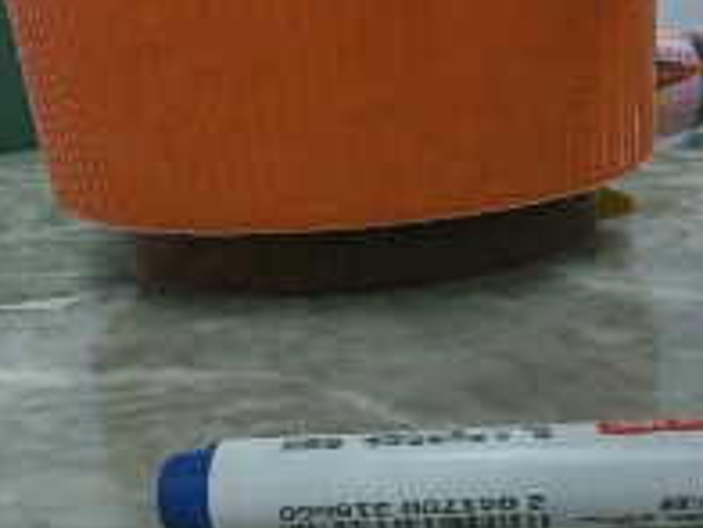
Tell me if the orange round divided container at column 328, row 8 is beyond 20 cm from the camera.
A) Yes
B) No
B
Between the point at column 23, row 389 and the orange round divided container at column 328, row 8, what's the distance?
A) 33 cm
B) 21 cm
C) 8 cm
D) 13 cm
C
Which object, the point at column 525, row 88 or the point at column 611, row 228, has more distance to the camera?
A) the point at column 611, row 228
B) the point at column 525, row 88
A
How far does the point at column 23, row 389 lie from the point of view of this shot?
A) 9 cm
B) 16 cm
B
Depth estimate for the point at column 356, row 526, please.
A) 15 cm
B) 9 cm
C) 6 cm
B
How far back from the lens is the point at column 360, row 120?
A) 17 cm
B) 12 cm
A
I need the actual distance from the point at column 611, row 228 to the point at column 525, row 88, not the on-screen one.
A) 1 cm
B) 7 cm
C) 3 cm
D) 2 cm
B
